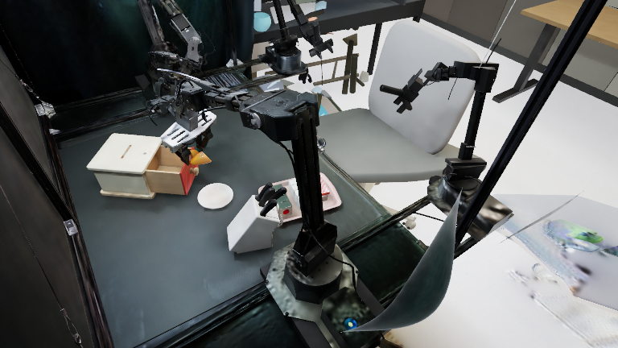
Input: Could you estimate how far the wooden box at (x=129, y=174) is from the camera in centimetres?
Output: 94.1 centimeters.
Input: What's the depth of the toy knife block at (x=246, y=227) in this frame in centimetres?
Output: 82.8 centimeters.
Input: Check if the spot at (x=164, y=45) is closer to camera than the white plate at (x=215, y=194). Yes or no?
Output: No.
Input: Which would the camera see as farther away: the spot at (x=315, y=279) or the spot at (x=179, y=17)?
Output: The spot at (x=179, y=17).
